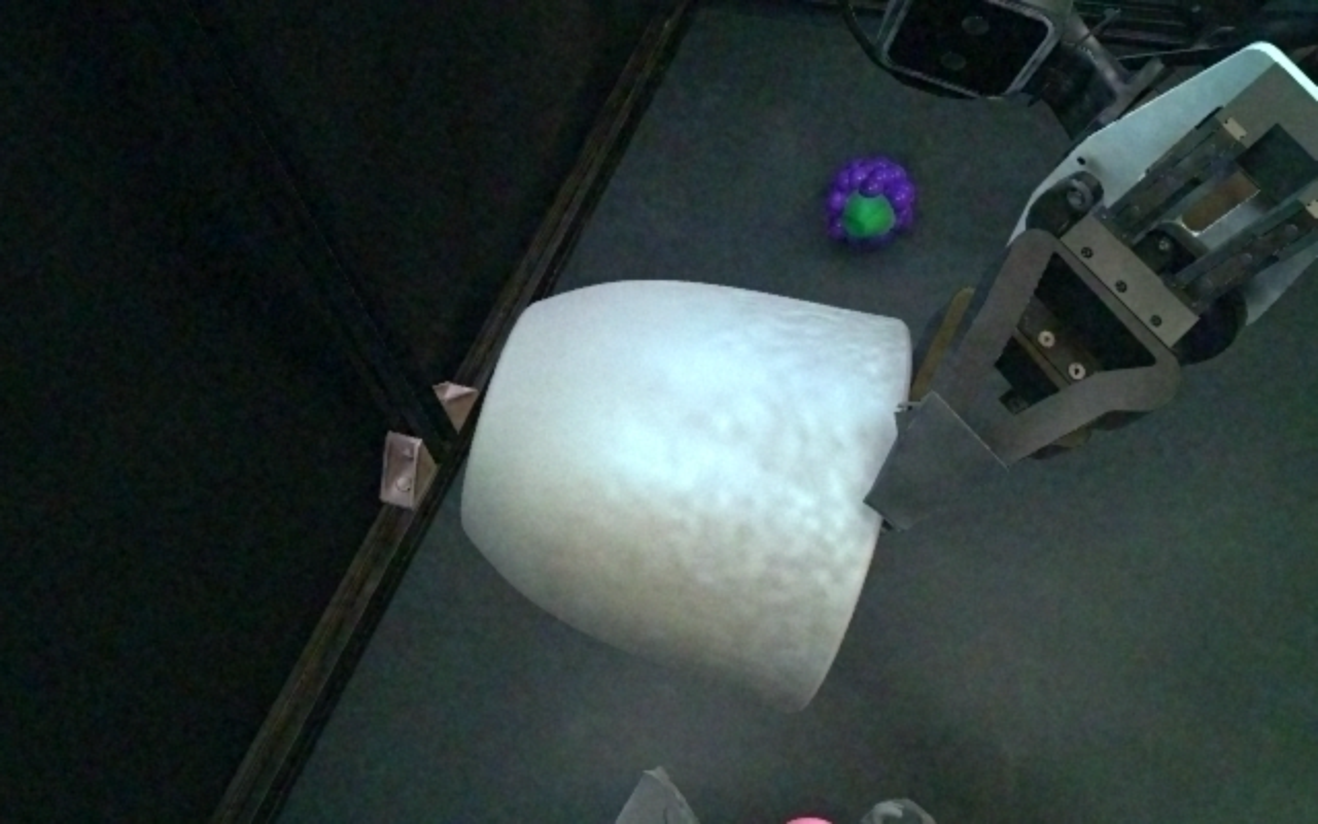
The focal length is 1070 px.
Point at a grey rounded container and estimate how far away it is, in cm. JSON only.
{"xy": [748, 532], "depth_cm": 27.3}
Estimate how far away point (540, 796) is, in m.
0.482
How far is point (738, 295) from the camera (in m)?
0.309
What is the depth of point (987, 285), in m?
0.269
